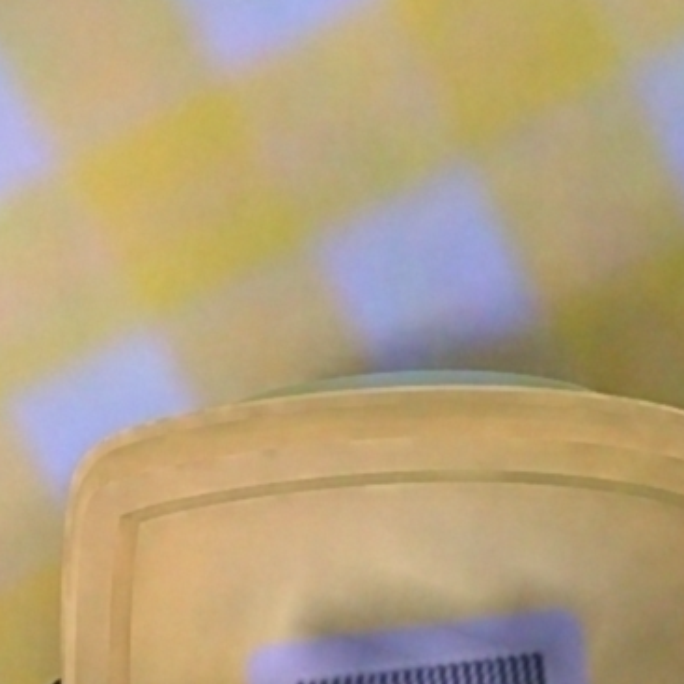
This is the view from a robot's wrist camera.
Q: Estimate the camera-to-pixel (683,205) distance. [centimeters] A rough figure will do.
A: 18 centimetres
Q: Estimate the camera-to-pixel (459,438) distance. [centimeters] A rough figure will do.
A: 10 centimetres
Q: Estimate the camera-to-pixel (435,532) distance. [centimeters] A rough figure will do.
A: 11 centimetres
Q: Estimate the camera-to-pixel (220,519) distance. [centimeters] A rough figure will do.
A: 11 centimetres
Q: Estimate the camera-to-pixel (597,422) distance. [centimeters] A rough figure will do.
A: 10 centimetres
